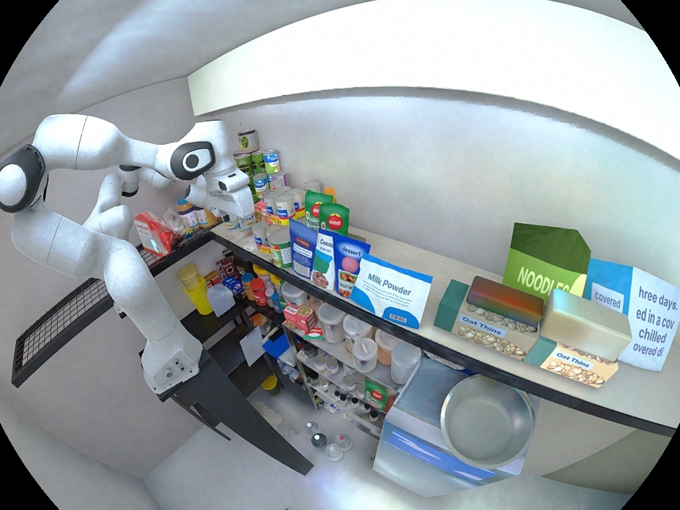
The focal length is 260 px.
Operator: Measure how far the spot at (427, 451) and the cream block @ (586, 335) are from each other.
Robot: 70.0 cm
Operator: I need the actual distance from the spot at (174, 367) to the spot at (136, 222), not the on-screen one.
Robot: 99.3 cm
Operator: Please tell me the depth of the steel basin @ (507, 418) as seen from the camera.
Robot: 69.3 cm
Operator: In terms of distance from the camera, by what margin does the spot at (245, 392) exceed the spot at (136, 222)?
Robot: 98.5 cm
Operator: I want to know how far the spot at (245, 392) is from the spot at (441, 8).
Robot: 280.1 cm
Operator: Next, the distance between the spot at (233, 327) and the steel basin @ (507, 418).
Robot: 217.8 cm
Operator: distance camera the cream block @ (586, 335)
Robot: 41.5 cm
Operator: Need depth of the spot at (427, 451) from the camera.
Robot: 75.6 cm
